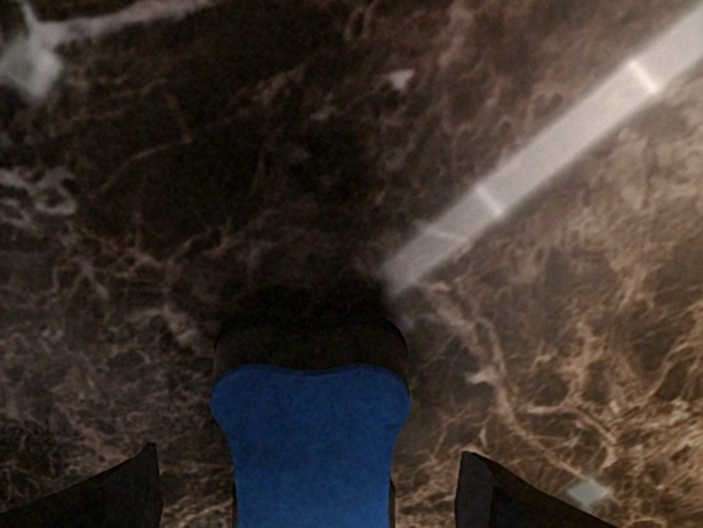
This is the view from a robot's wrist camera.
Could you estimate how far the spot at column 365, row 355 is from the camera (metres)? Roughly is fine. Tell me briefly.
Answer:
The camera sees the spot at column 365, row 355 at a depth of 0.14 metres.
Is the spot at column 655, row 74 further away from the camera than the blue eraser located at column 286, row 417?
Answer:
nope
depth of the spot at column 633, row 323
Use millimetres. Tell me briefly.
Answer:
The spot at column 633, row 323 sits 157 millimetres from the camera.
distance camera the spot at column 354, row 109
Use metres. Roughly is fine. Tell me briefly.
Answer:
The depth of the spot at column 354, row 109 is 0.13 metres.
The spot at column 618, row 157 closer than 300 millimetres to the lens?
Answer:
yep
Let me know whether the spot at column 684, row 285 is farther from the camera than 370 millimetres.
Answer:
nope
